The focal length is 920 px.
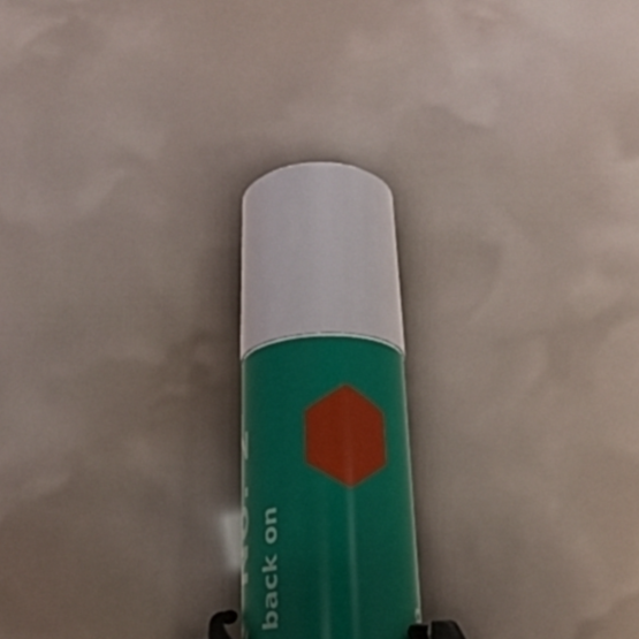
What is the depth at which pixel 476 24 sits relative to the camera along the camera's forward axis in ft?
0.446

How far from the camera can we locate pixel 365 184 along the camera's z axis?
0.110 metres

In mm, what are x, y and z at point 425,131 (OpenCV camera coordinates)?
(15, -27, 131)

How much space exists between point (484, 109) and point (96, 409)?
68 mm

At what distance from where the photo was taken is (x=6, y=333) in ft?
0.407

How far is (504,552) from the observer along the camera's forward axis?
11.4cm

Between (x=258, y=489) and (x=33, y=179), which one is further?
(x=33, y=179)

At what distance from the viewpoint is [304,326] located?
10.1 centimetres

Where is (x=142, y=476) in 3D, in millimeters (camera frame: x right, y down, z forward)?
(-22, 20, 118)

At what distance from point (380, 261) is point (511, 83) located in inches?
1.70

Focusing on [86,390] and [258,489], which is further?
[86,390]

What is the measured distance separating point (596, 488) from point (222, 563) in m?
0.048

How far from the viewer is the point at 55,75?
0.444 ft

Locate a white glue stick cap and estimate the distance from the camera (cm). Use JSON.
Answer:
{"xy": [299, 261], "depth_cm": 10.4}

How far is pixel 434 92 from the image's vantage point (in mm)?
133

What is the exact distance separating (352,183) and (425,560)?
0.154 ft

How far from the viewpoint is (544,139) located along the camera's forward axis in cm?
13.0
